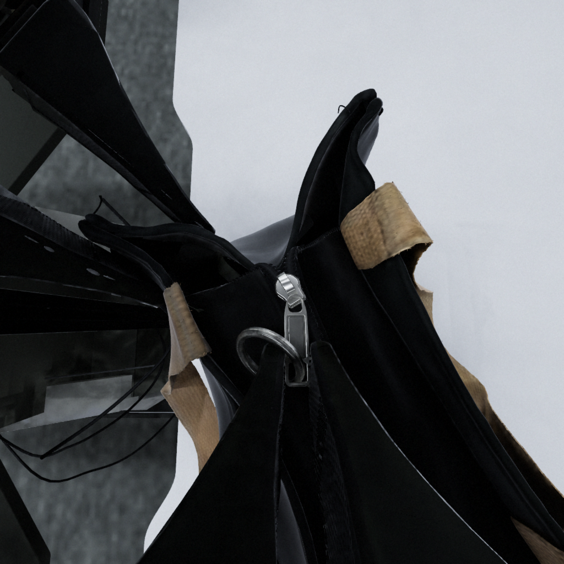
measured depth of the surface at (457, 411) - 108 millimeters
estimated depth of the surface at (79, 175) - 1107 millimeters
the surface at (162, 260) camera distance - 135 millimeters
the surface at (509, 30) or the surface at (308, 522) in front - the surface at (308, 522)
